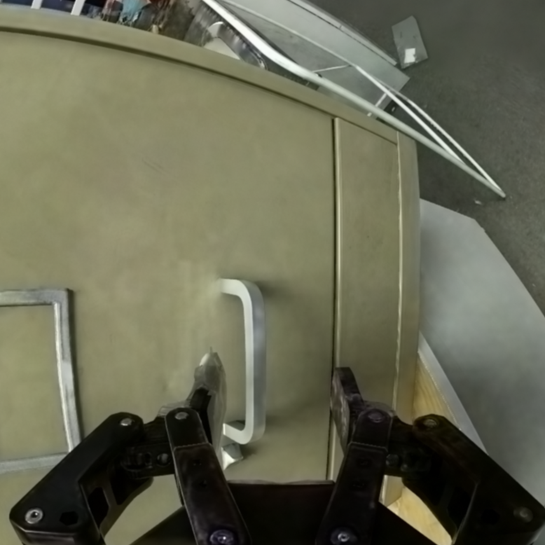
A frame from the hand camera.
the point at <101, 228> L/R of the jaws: left
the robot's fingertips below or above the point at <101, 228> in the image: below
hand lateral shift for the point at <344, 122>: right: 0.055 m
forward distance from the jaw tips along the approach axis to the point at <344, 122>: 0.144 m
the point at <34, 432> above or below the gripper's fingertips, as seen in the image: below
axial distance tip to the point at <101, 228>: 0.015 m
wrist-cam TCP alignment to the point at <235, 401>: left: 0.024 m; down: 0.041 m
